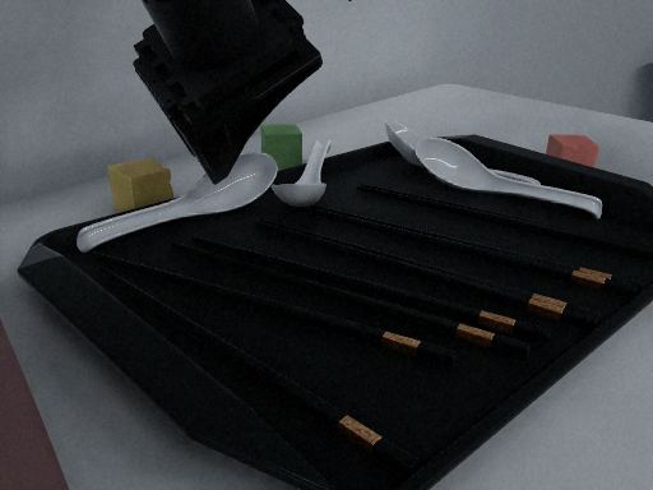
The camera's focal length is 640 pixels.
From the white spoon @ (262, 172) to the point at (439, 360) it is 24 cm.
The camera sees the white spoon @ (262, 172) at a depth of 51 cm.
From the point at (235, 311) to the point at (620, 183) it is 33 cm.
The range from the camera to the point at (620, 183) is 51 cm.
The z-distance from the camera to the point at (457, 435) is 28 cm.
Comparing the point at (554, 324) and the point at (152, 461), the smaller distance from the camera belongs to the point at (152, 461).
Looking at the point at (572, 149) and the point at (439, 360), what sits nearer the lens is the point at (439, 360).
